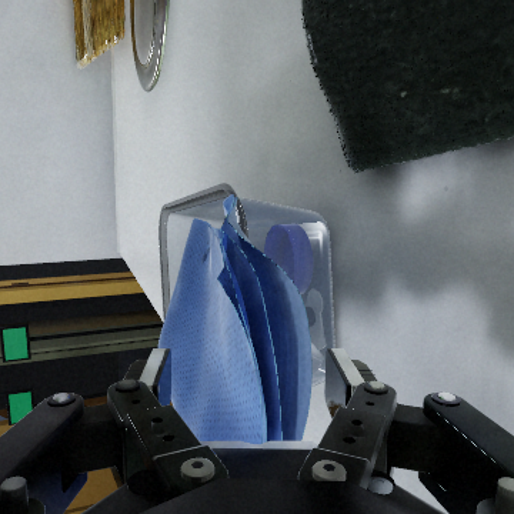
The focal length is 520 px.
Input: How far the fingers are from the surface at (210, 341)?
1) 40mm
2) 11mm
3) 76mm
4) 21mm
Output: 3)
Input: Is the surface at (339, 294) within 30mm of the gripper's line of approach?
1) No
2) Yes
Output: 1)
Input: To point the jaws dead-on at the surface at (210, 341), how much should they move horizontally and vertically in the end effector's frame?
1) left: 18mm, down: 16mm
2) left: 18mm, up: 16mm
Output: 1)
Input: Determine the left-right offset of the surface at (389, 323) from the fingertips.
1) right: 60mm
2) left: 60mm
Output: 1)
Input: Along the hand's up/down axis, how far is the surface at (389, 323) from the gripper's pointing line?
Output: Up: 11mm
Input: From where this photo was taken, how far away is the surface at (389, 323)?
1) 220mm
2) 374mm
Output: 1)
